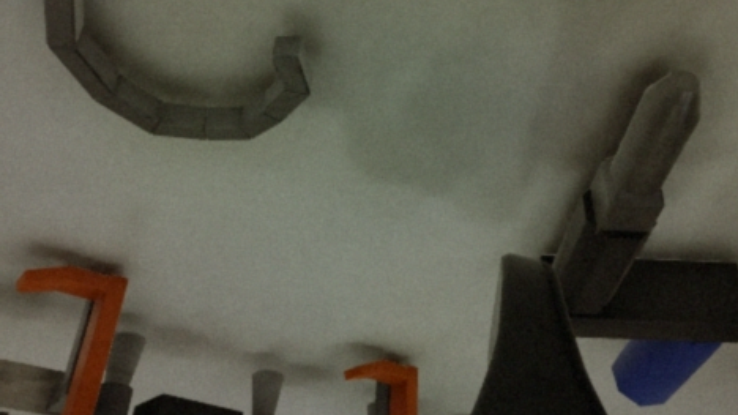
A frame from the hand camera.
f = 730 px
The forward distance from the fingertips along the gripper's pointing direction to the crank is 1.2 centimetres.
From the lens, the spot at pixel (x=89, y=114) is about 11.2 centimetres away.
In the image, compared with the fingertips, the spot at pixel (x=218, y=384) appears lower.
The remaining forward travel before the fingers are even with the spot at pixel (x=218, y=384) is 8.1 centimetres.
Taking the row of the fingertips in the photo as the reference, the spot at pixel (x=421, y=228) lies above it.
